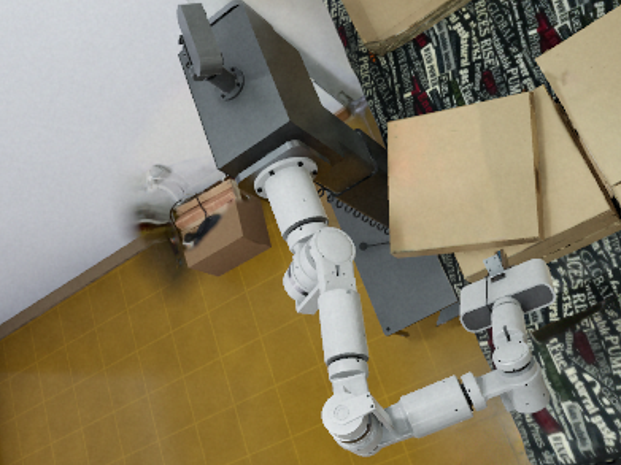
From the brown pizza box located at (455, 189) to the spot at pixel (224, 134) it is 0.52 m.
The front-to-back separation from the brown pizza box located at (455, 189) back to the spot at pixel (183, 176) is 1.41 m.
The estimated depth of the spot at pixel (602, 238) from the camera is 1.65 m.
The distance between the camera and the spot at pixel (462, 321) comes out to 1.33 m.
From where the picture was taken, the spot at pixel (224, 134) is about 1.47 m away.
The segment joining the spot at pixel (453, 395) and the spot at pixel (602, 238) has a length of 0.66 m.
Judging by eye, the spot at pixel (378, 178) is 1.90 m from the camera.
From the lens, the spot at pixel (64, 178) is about 2.79 m away.
